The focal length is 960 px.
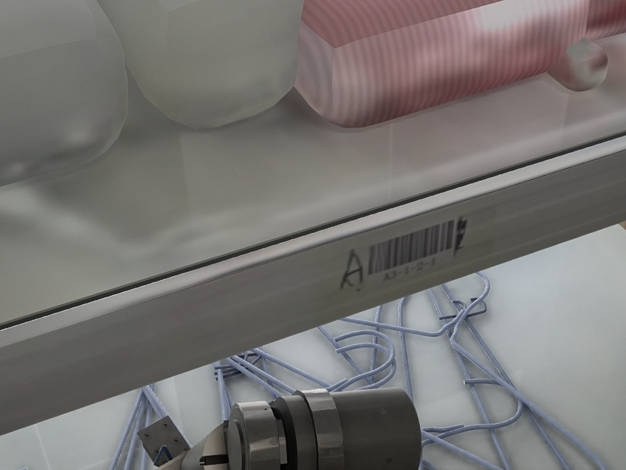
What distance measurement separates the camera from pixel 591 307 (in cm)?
105.9

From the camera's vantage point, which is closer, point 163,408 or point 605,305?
point 163,408

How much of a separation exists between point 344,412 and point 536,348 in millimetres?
545

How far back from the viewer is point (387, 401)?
20.83 inches

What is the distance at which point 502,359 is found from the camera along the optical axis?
1.004 metres

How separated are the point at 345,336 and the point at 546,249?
29.0 centimetres

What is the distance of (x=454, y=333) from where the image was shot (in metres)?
1.012

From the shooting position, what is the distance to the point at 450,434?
3.015 ft

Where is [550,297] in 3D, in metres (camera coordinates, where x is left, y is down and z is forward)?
(-0.264, 0.070, 1.073)

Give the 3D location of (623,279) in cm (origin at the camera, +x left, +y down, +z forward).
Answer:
(-35.1, 5.1, 109.3)

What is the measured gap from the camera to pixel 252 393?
0.977 meters

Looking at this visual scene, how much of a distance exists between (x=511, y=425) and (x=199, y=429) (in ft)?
1.002

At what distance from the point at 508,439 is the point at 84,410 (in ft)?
1.379

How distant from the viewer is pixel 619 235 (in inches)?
45.36

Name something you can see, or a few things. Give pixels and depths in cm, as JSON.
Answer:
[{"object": "lilac hanger", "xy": [340, 386], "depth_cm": 95.1}]

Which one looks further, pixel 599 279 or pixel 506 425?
pixel 599 279

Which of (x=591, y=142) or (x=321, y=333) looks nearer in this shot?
(x=591, y=142)

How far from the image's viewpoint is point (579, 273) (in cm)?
110.3
